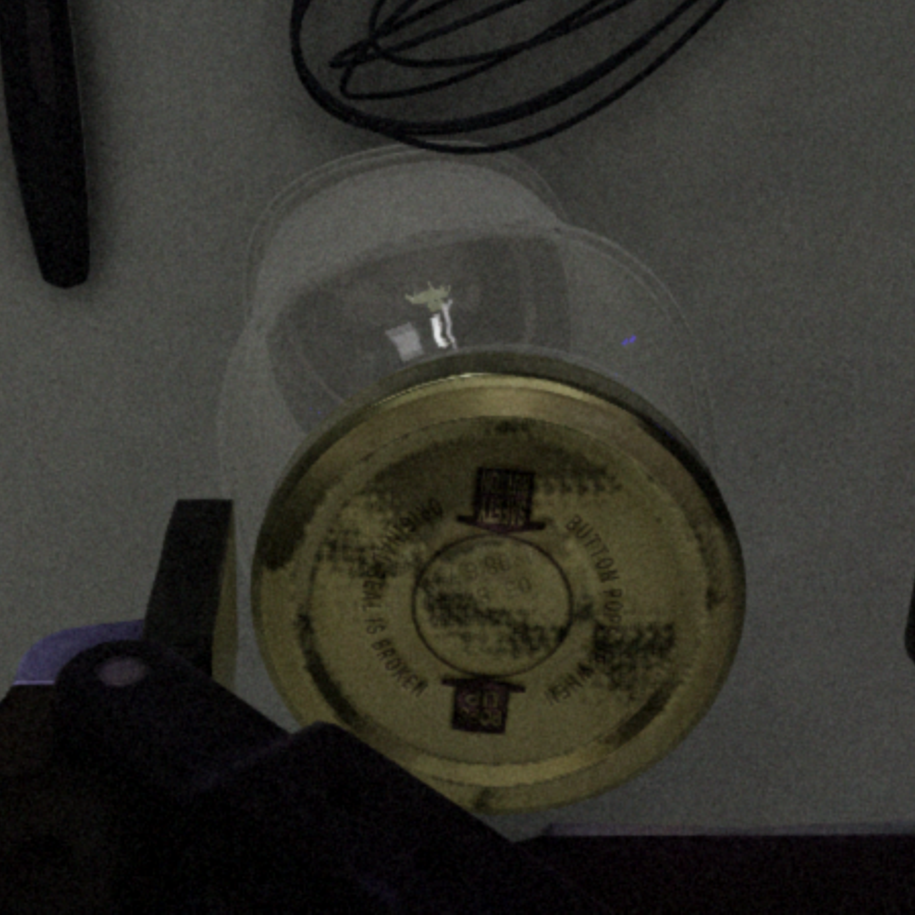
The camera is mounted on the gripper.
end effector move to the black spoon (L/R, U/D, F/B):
Left 0.097 metres / up 0.025 metres / forward 0.158 metres
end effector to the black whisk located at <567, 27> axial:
0.126 metres
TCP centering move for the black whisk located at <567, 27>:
Right 0.020 metres / up 0.057 metres
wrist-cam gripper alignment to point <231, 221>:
Left 0.056 metres / up 0.006 metres
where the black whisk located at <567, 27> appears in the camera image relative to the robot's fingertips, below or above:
Above
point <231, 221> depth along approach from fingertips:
0.171 metres
